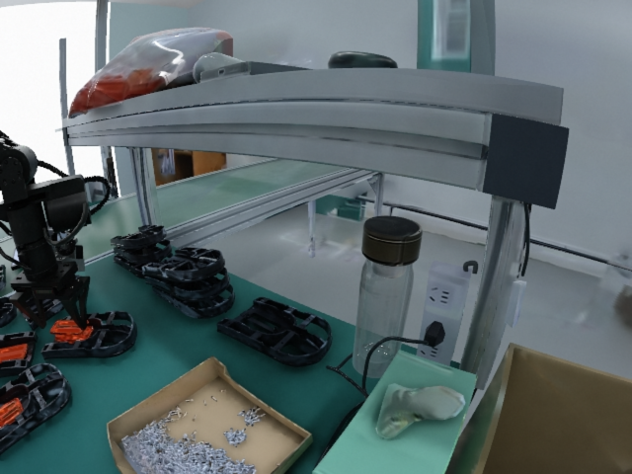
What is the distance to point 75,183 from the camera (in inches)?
13.28

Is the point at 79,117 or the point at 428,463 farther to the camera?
the point at 79,117

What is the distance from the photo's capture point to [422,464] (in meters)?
0.183

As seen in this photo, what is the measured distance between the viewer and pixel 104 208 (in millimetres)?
1065

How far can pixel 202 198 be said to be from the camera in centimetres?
115.2

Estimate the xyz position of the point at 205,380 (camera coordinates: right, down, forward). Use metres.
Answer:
(-0.138, 0.181, 0.359)

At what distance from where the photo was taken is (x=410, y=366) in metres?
0.280

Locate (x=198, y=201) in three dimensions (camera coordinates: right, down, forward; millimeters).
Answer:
(-429, -129, 1117)

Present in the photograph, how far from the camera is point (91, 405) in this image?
29.9 centimetres

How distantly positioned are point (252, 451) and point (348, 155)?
0.984 ft

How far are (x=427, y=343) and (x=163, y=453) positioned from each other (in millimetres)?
318

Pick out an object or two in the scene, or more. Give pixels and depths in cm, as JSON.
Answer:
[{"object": "aluminium shelf rack", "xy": [525, 161], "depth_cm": 12.7}, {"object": "black plug", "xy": [437, 332], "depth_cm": 34.1}, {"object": "cardboard screw tray", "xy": [261, 446], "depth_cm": 28.4}, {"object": "orange translucent plate", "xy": [69, 325], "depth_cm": 39.7}]

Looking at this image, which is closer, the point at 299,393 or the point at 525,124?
the point at 525,124

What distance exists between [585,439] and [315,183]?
128.2 cm

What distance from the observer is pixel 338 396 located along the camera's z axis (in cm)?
35.6

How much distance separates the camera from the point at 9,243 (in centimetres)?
74.9

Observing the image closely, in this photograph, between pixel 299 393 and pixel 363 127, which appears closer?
pixel 363 127

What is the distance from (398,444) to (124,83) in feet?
1.533
